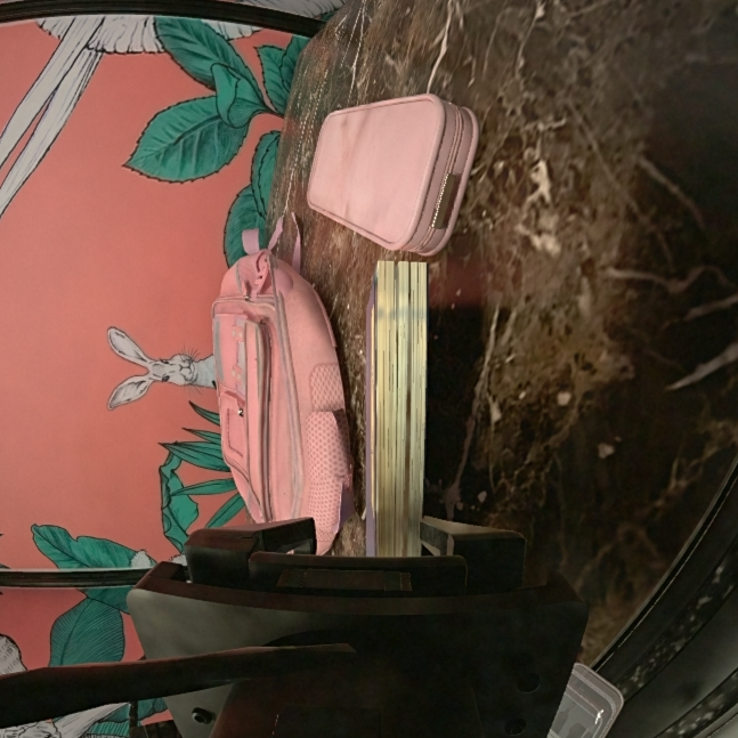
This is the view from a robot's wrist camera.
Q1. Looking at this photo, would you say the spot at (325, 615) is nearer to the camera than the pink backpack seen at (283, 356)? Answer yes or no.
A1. Yes

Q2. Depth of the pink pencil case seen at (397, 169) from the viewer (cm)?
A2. 20.5 centimeters

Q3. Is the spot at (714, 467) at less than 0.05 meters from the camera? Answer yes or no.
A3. No

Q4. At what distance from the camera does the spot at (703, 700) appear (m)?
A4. 0.071 meters

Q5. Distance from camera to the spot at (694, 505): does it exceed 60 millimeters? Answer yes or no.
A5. Yes

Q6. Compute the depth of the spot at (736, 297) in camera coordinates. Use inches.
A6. 3.3 inches

